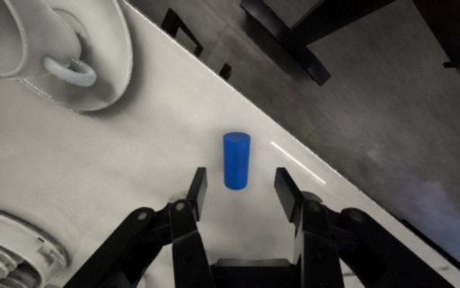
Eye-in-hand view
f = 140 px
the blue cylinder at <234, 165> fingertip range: 15 mm.
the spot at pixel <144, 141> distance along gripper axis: 46 mm.
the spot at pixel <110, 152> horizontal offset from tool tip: Left by 161 mm.
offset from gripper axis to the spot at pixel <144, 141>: Left by 114 mm, up by 12 mm.
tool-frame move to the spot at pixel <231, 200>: Left by 8 mm, down by 82 mm, forward by 45 mm.
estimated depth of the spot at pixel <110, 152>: 171 mm.
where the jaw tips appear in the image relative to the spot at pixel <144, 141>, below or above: Below.
